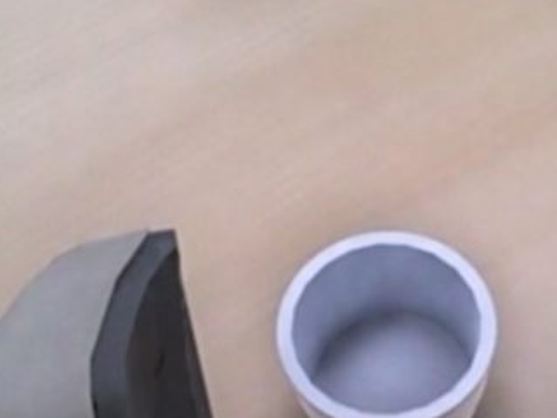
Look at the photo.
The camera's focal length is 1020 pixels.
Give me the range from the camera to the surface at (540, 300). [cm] 15.8 centimeters.
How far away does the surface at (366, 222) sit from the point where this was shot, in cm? 17.0 centimeters.
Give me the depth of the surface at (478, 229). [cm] 16.6 centimeters.
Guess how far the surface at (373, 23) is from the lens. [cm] 19.4 centimeters.
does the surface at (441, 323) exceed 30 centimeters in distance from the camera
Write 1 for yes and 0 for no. 0
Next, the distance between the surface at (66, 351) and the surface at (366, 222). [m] 0.086 meters.
